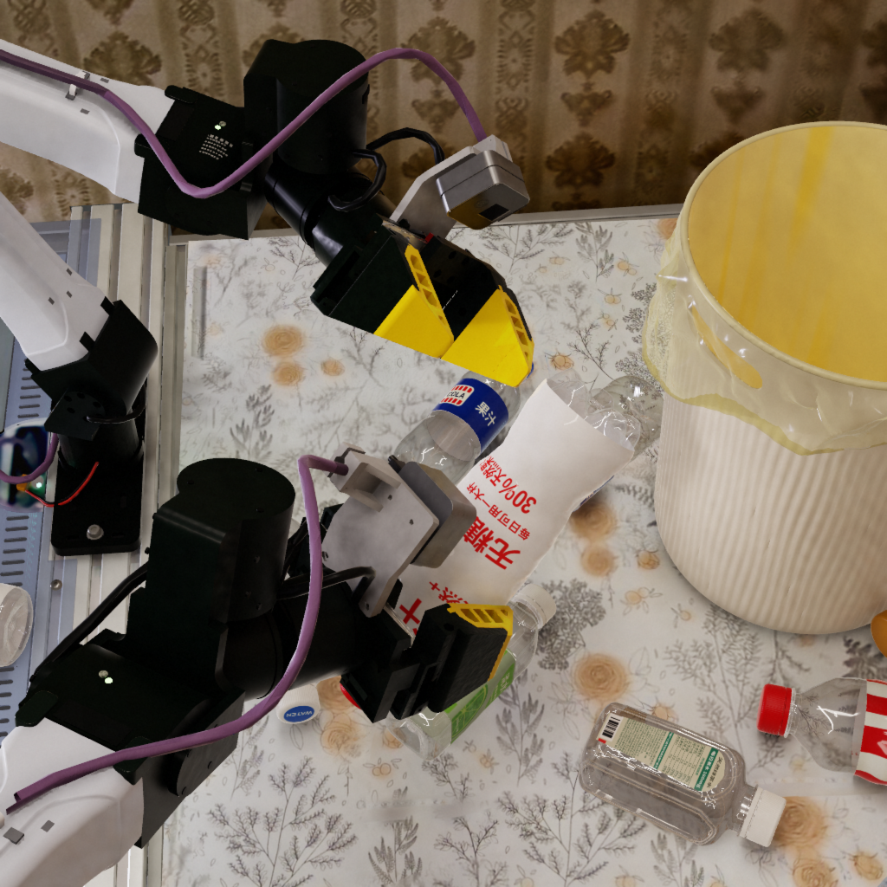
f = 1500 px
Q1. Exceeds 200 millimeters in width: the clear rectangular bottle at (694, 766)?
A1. No

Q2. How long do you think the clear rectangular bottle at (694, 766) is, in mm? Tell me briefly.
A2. Roughly 116 millimeters.

